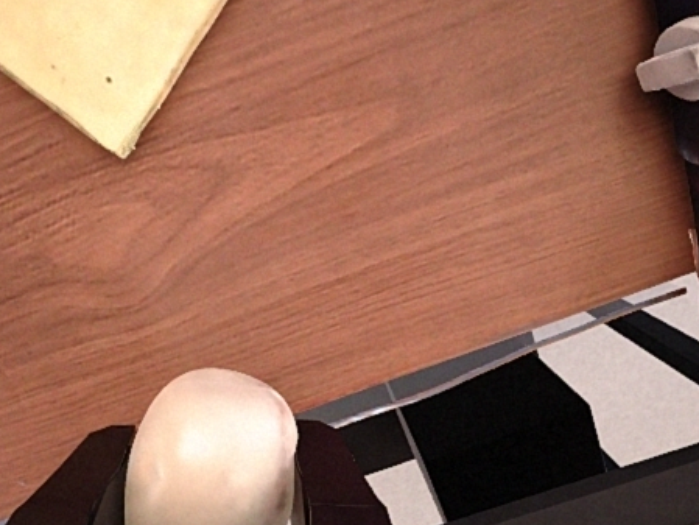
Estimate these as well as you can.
- Tell me which of the point at x=502, y=334 and the point at x=173, y=274 sits nearer to the lens.
- the point at x=173, y=274
- what depth is the point at x=168, y=44 at
Give it in millimetres.
- 155 mm
- Distance from camera to the point at x=97, y=228: does it exceed 300 mm? Answer yes or no.
- no
